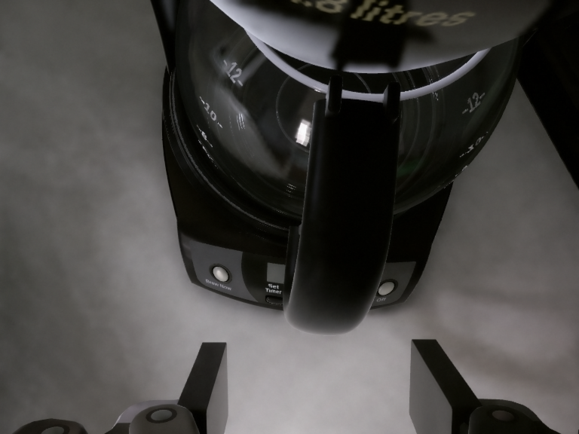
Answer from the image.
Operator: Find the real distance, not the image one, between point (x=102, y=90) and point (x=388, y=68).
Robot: Roughly 28.0 cm
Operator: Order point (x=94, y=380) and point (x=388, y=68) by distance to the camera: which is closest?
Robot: Point (x=388, y=68)
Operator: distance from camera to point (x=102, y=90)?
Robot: Roughly 36.5 cm
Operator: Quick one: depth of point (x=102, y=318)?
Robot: Roughly 34.0 cm
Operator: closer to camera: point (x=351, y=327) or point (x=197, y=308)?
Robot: Point (x=351, y=327)
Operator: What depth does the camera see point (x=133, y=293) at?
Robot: Roughly 34.3 cm
